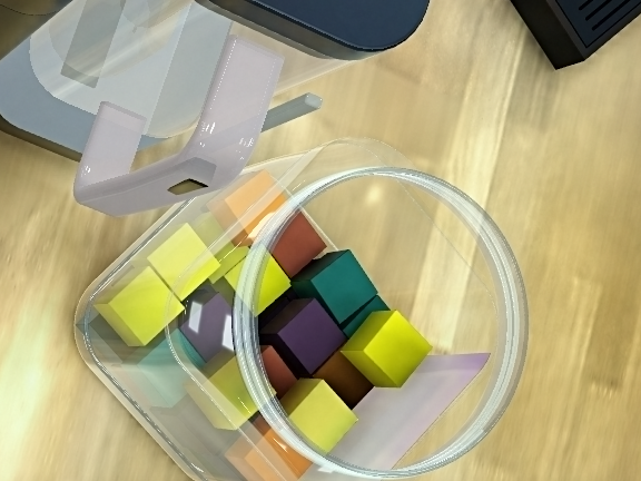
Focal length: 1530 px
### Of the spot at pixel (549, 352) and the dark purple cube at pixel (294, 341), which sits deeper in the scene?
The spot at pixel (549, 352).

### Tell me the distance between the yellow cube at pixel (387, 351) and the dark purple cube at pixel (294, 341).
About 0.044 m.

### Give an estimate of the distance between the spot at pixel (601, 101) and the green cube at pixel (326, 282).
About 0.226 m.

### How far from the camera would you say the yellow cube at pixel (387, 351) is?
About 0.695 m.

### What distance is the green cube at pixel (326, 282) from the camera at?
About 0.713 m.

